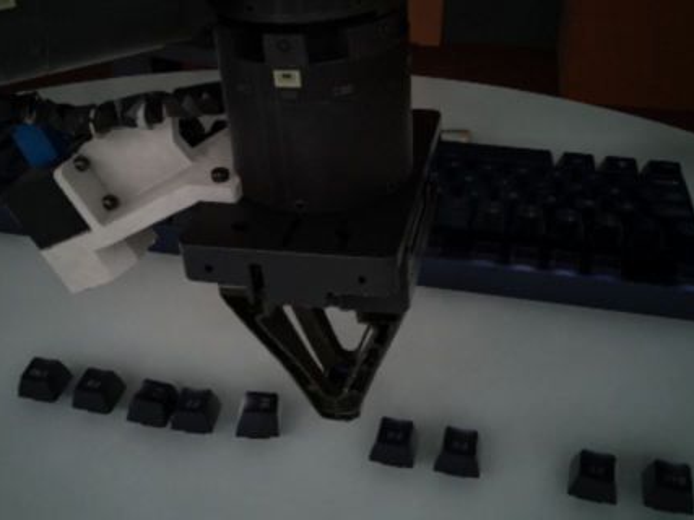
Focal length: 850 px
- deeper of pixel (574, 226) and pixel (72, 18): pixel (574, 226)
- deeper of pixel (119, 296) and pixel (670, 444): pixel (119, 296)
- deeper of pixel (581, 304) and pixel (286, 119): pixel (581, 304)
- deeper of pixel (150, 187) and the black keyboard seen at (620, 213): the black keyboard seen at (620, 213)
